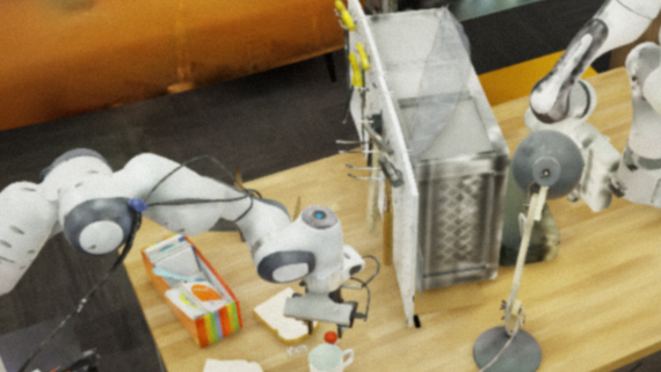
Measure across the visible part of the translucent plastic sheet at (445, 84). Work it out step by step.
Physical size: about 10.2 cm
Opposite edges: (421, 77), (463, 90)
Size in the image = sqrt((463 - 421)^2 + (90 - 77)^2) = 44 px
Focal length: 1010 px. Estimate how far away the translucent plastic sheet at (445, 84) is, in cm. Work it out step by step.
Distance from the camera = focal length * physical size / size in the image = 1010 * 10.2 / 44 = 234.1 cm
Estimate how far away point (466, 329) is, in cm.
227.0
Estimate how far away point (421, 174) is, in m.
2.095
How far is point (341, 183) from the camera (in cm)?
261.7
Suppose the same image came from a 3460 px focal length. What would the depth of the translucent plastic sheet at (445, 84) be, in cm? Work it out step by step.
Distance from the camera = focal length * physical size / size in the image = 3460 * 10.2 / 44 = 802.1 cm
